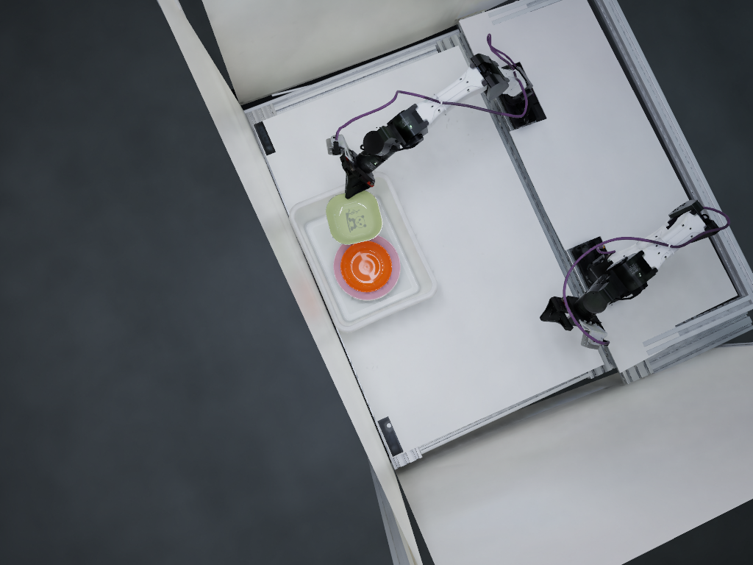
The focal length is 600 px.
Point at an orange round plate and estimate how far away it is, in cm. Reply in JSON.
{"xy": [374, 269], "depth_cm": 180.3}
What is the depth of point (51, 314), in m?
2.50
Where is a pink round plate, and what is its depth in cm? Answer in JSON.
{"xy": [340, 279], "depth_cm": 178.8}
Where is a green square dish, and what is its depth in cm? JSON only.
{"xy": [365, 212], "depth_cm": 166.3}
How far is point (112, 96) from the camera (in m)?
2.64
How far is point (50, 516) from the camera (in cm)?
238.9
